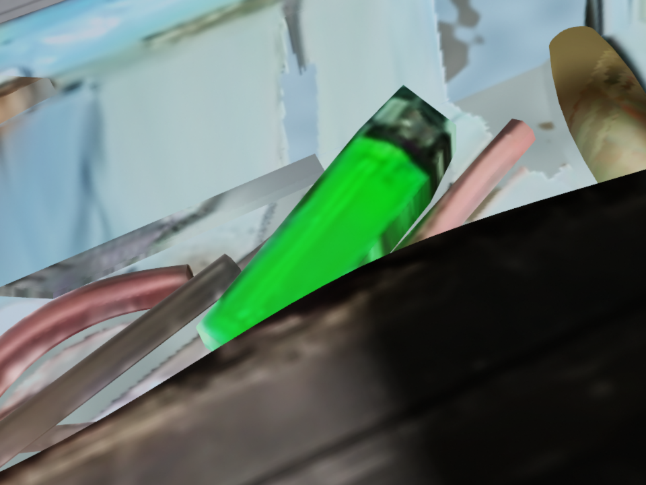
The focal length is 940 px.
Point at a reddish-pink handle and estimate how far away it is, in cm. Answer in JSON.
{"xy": [107, 297], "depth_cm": 21.7}
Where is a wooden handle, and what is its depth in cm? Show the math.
Position in the image: (620, 141)
Edge pixels: (565, 120), (639, 83)
Apparent span = √((639 - 565)² + (120 - 83)²) = 83 px
Physical span ≈ 2.1 cm
Distance = focal length · physical span / apparent span = 940 · 2.1 / 83 = 23.8 cm
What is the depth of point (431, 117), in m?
0.229
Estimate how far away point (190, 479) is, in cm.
10.9
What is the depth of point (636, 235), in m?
0.127
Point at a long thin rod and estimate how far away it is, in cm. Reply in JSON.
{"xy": [113, 351], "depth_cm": 20.4}
